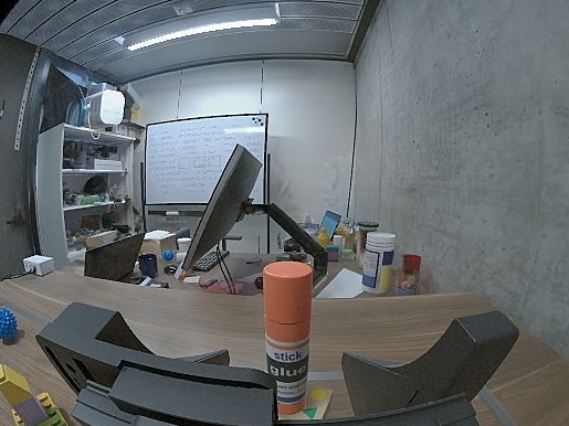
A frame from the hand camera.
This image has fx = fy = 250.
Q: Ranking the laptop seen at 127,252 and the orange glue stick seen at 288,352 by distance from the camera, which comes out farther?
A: laptop
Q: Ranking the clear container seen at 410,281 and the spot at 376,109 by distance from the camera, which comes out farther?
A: spot at 376,109
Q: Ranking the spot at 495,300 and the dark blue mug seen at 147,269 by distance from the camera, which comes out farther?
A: dark blue mug seen at 147,269
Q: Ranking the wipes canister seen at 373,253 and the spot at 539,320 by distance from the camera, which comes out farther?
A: wipes canister seen at 373,253
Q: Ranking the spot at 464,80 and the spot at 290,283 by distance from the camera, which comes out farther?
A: spot at 464,80
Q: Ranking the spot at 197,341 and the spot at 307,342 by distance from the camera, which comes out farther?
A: spot at 197,341
